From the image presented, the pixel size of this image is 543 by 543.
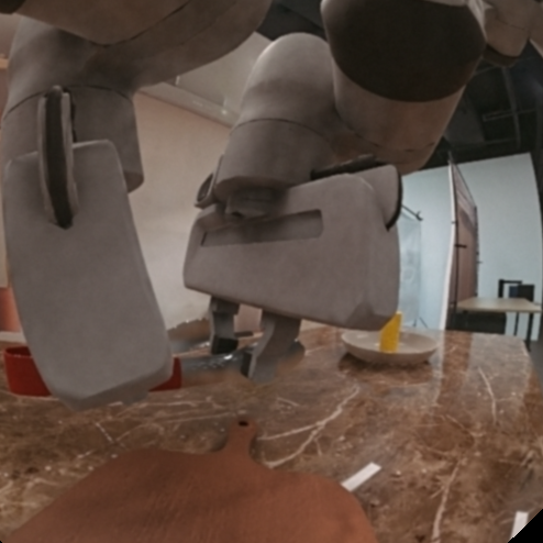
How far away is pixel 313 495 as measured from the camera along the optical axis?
0.153m

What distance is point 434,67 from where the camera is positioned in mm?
83

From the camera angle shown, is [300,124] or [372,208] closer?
[372,208]

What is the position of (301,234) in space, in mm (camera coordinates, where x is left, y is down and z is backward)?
(-16, -19, -139)

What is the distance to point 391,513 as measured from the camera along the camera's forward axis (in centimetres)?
13.5

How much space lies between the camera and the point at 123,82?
101 mm

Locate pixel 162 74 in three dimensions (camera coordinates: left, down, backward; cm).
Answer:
(6.1, -11.0, -11.2)

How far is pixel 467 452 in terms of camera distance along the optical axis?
0.190 m

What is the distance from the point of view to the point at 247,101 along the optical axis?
18.0 centimetres

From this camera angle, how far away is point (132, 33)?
0.065 meters

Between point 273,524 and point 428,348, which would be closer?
point 273,524

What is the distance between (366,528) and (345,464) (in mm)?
101

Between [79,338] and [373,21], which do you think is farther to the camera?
[373,21]

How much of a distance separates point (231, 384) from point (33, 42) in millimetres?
460

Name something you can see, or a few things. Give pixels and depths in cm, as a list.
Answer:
- light gray plate (417, 347): 61.4 cm

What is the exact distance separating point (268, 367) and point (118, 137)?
0.505 feet

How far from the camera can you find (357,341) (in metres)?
0.684

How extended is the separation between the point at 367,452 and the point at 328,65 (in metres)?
0.374
